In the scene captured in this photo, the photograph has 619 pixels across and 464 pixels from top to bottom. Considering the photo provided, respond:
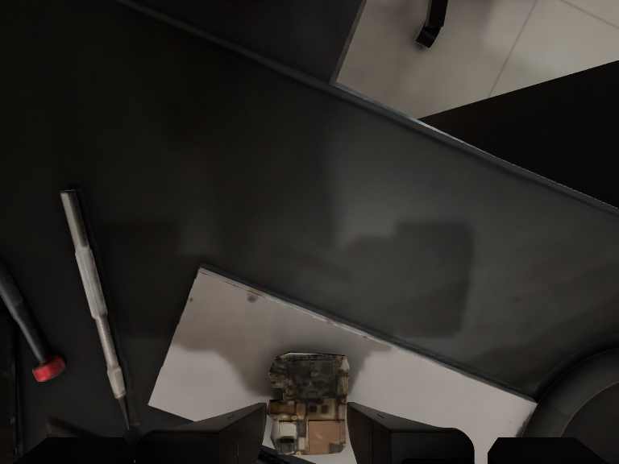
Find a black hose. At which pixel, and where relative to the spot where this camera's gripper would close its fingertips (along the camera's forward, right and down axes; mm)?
(568, 403), offset (1, 145, -3)

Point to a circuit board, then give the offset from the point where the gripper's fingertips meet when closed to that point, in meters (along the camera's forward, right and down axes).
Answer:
[304,429], offset (0.003, -0.003, 0.013)

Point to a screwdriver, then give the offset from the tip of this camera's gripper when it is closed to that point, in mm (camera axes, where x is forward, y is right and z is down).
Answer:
(39, 370), offset (-1, -150, -22)

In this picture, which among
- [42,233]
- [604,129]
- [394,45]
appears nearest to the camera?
[42,233]

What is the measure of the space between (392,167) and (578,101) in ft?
0.767

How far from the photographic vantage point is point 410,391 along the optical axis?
190mm

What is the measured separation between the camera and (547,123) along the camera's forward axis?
304mm

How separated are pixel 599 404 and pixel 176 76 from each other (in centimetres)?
30.5

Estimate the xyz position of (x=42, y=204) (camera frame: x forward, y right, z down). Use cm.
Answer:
(16.9, -14.0, -1.5)

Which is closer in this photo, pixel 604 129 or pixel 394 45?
pixel 604 129

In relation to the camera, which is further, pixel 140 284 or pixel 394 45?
pixel 394 45

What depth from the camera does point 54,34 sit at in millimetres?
150

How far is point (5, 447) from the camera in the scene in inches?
7.98

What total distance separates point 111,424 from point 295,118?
0.217 metres

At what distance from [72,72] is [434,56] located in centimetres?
87.3

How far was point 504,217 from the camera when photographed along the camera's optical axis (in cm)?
17.1

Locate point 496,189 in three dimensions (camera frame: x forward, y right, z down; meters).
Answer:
(0.167, 0.097, -0.022)

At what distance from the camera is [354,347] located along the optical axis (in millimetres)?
183

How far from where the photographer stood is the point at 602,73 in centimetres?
26.4

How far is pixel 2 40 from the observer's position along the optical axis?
15.0 centimetres

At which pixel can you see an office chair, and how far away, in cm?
(426,30), 75.8 cm
